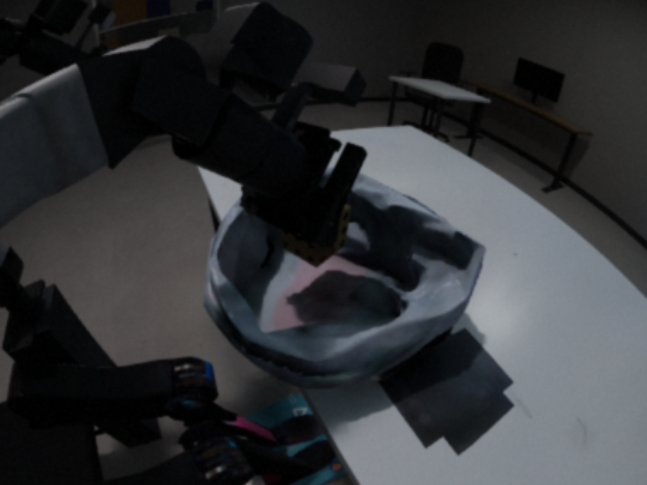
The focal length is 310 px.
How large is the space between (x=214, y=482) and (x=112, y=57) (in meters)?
0.530

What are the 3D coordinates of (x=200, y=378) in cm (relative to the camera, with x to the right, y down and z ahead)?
(-23.5, 25.4, 52.3)

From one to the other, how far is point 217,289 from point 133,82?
7.48 inches

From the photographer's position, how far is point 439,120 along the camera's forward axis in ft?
6.475

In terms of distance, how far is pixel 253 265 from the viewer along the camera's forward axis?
17.44 inches

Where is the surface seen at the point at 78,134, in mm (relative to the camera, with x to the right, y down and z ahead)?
(-108, -52, 104)

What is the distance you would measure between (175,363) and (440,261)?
516 mm

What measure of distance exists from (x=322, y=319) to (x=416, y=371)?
13.1cm

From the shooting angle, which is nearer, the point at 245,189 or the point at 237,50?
the point at 237,50

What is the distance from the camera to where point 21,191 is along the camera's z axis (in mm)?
94

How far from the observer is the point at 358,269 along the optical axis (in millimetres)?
462

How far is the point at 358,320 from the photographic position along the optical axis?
362mm

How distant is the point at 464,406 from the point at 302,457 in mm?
715

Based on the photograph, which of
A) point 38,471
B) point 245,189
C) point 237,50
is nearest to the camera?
point 237,50

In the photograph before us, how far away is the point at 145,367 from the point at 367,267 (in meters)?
0.461

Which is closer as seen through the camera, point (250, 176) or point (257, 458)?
point (250, 176)

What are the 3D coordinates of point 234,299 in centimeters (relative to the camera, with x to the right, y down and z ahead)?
(-7.8, 4.9, 26.2)

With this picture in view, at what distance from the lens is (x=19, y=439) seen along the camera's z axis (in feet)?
1.241

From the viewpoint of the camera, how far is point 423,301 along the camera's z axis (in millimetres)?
311

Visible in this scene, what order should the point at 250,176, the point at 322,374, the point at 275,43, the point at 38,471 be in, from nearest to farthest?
the point at 275,43 < the point at 250,176 < the point at 322,374 < the point at 38,471

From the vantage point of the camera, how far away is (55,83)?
0.086 metres

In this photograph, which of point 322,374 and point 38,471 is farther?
point 38,471

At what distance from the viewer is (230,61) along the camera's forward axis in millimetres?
162
